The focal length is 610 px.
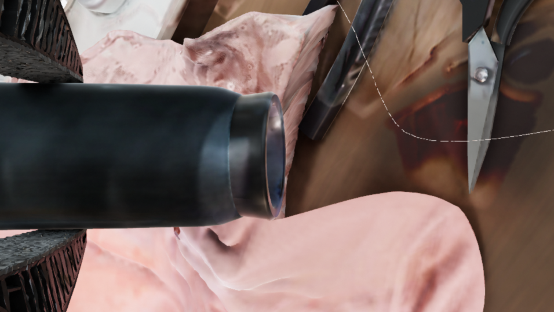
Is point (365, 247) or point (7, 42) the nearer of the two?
point (7, 42)

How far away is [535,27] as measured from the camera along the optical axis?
1.101 feet

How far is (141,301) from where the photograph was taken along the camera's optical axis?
0.439m

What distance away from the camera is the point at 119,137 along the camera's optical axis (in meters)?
0.161

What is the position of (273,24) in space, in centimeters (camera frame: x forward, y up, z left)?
(35.2, 7.7, 0.2)

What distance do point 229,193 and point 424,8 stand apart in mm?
258

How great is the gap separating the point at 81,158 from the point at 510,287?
27.9 cm

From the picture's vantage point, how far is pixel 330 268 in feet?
1.173

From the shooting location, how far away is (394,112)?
39.2 centimetres

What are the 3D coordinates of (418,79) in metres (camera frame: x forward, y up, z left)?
(0.381, 0.048, -0.089)

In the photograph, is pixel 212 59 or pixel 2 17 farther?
pixel 212 59

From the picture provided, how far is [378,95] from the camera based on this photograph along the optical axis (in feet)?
1.310

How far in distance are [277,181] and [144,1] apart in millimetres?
307

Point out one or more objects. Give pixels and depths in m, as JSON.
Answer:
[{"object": "dark cylinder", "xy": [222, 148], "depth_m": 0.159}, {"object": "scissors", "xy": [480, 59], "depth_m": 0.347}]

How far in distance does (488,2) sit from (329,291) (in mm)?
193

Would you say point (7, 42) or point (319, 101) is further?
point (319, 101)

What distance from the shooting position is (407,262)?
1.216 ft

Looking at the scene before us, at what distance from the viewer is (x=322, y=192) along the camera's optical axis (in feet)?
1.417
